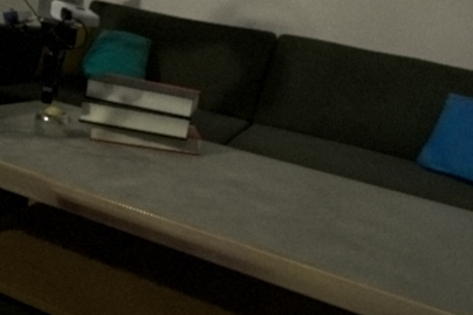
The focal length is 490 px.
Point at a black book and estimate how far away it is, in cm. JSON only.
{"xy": [138, 122], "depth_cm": 106.5}
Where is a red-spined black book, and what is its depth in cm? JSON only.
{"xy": [117, 91], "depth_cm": 107.5}
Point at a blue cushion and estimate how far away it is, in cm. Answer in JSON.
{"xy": [472, 134], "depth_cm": 146.5}
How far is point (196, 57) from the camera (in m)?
1.93
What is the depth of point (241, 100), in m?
1.87
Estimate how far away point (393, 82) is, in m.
1.72
